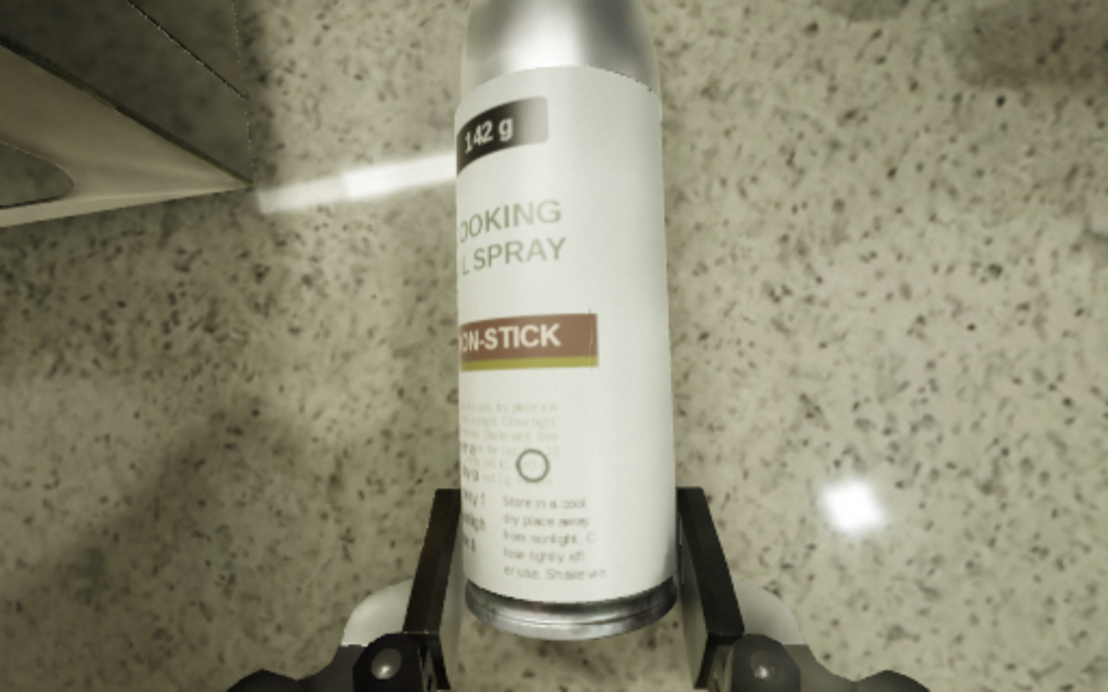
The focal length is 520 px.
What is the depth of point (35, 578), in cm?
17.8
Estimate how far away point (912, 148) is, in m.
0.177
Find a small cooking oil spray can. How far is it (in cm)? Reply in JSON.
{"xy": [561, 559], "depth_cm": 10.5}
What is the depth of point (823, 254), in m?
0.176
